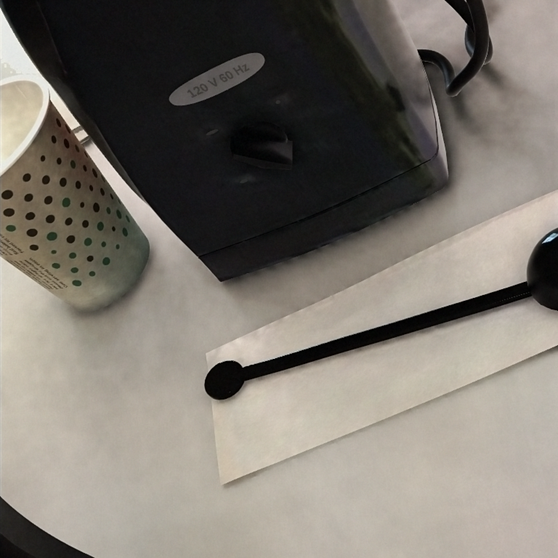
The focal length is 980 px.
### Say the depth of the black coffee scoop at <547, 248>.
15.9 inches

### Give me the range from the camera to the napkin at <300, 402>.
17.6 inches

### Along the viewing direction, how far away is the black cable at <477, 27>?
17.5 inches

### Quick one: how much further out is the spot at pixel <440, 130> than the spot at pixel <345, 9>?
3.6 inches

### If you measured from the camera, would the spot at pixel <164, 432> or the spot at pixel <98, 154> be closer?
the spot at pixel <164, 432>

### Which object, the spot at pixel <5, 29> or the spot at pixel <221, 480>, has more distance to the camera?
the spot at pixel <5, 29>

### camera to the spot at pixel <229, 462> distance pls
17.5 inches

### Can you measure the black cable at <477, 27> to the black coffee scoop at <547, 248>?
4.3 inches

